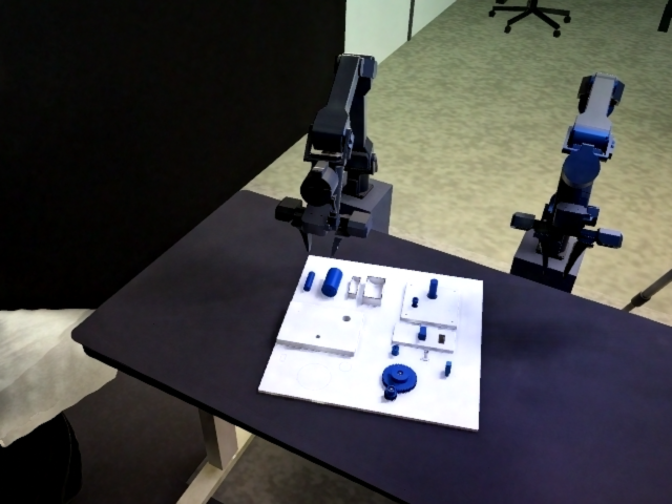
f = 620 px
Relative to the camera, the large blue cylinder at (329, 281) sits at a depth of 50in.
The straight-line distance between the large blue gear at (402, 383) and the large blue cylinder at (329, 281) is 11in.
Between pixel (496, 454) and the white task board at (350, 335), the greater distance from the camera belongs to the white task board at (350, 335).
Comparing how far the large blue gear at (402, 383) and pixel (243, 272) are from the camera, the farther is pixel (243, 272).
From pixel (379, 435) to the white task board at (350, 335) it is 8in.
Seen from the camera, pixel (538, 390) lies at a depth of 44in.
